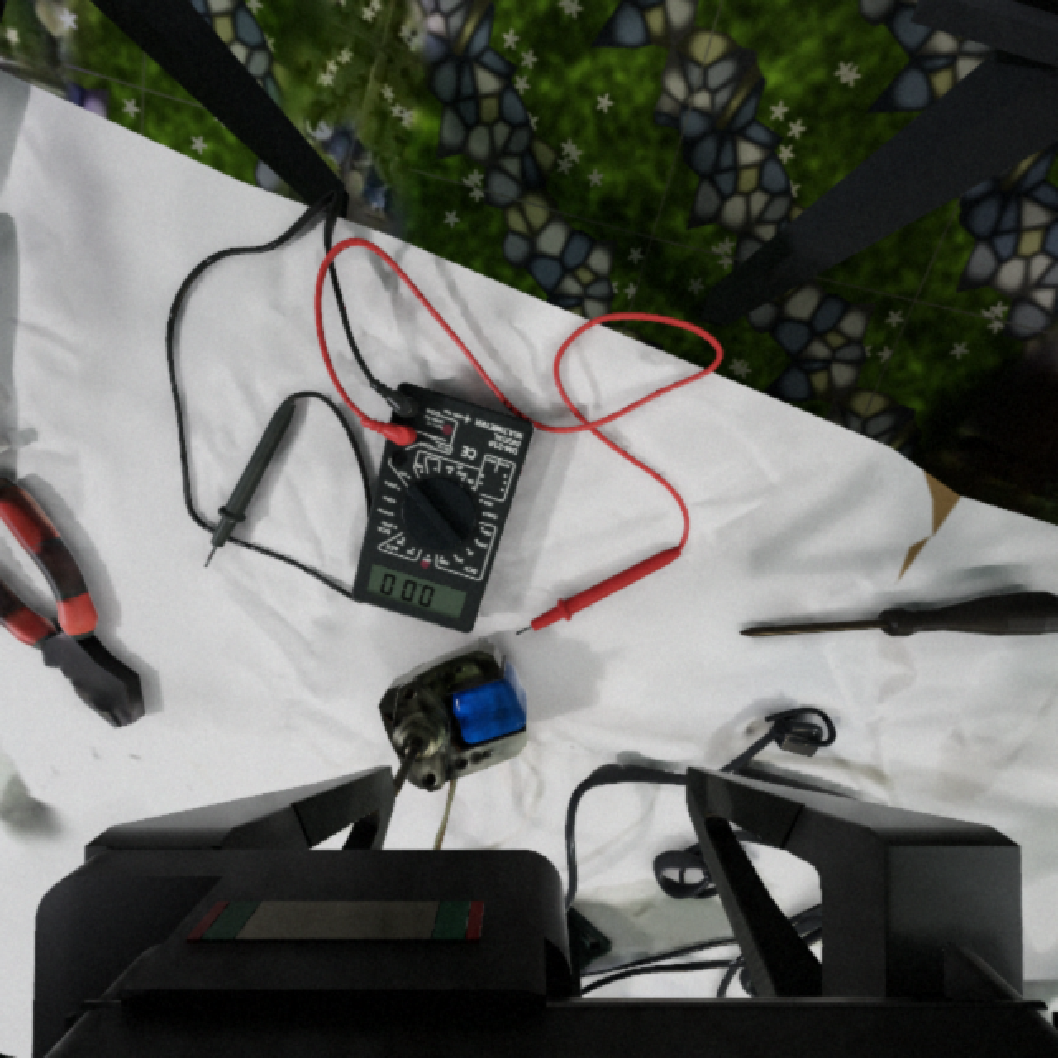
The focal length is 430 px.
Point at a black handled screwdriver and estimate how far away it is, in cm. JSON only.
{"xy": [1025, 617], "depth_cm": 22.5}
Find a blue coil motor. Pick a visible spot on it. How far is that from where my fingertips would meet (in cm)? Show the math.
Where the fingertips would meet: at (540, 788), depth ≈ 13.6 cm
Blue coil motor: at (447, 683), depth ≈ 23.7 cm
Ahead = object depth - fingertip depth = 23.7 - 13.6 = 10.1 cm
Right of the fingertips ≈ -4.9 cm
Down from the fingertips ≈ 0.3 cm
Straight-line distance = √(ahead² + right² + down²) = √(10.1² + (-4.9)² + 0.3²) = 11.2 cm
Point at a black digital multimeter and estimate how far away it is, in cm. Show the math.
Location: (458, 495)
Edges: (391, 611), (455, 398)
Span in the image = √((455 - 391)² + (611 - 398)²) = 222 px
Real span ≈ 11.9 cm
Distance from the camera = focal length × real span / span in the image = 430 × 11.9 / 222 = 23.0 cm
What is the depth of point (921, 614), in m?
0.238
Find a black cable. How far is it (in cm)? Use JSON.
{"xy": [592, 779], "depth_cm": 26.0}
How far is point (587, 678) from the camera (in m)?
0.269
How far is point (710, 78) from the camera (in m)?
0.618
